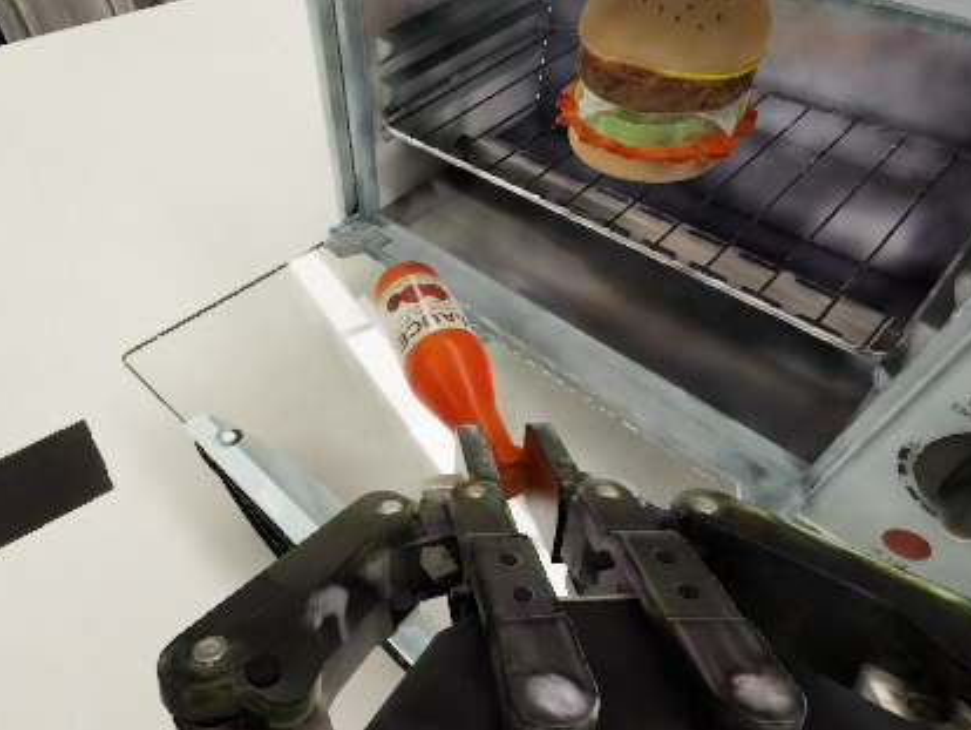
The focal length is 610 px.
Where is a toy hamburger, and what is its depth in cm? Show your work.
Location: (695, 99)
Edge pixels: (577, 57), (750, 99)
Apparent size = sqrt((750 - 577)**2 + (99 - 57)**2) = 178 px
Actual size ~ 6.8 cm
Distance = focal length * actual size / apparent size = 610 * 6.8 / 178 = 23.3 cm
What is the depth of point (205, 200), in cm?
41.9
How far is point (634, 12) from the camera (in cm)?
21.2
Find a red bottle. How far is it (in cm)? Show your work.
Location: (442, 369)
Edge pixels: (417, 400), (489, 363)
Apparent size = sqrt((489 - 417)**2 + (400 - 363)**2) = 81 px
Actual size ~ 2.6 cm
Distance = focal length * actual size / apparent size = 610 * 2.6 / 81 = 19.6 cm
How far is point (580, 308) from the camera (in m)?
0.298
